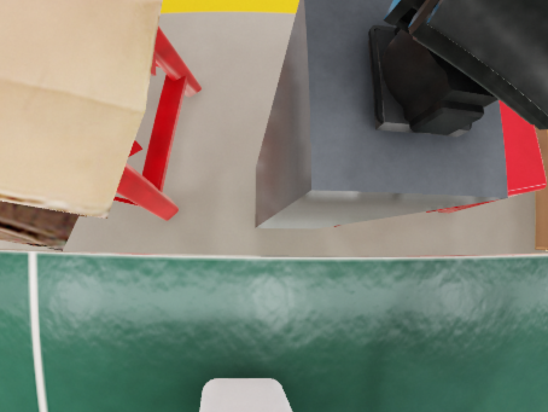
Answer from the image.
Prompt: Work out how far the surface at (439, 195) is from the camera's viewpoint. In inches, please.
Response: Its depth is about 9.5 inches.

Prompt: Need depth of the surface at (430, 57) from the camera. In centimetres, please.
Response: It's 17.2 centimetres away.

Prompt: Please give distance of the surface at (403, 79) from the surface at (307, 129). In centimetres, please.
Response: Close to 6.9 centimetres.

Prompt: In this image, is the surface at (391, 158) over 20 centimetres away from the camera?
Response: Yes.

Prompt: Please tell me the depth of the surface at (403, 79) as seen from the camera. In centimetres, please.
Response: It's about 20.3 centimetres away.

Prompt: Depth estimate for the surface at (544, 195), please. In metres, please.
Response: Approximately 0.962 metres.

